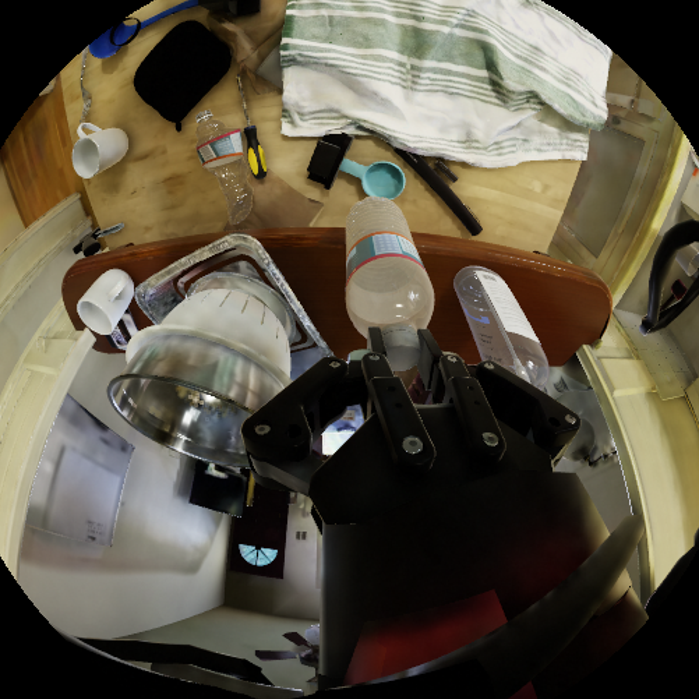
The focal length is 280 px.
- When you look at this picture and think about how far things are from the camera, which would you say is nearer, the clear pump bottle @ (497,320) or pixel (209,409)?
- The clear pump bottle @ (497,320) sits closer.
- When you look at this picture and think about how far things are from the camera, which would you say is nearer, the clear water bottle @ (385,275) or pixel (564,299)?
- The clear water bottle @ (385,275) sits closer.
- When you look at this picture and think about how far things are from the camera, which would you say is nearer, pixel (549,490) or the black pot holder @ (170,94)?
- Pixel (549,490) sits closer.
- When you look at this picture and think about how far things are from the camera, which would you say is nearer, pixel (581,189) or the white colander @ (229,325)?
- The white colander @ (229,325) sits closer.
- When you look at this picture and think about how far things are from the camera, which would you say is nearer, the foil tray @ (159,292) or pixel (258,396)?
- Pixel (258,396) sits closer.
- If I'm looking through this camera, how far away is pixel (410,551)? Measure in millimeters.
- About 36 millimeters.
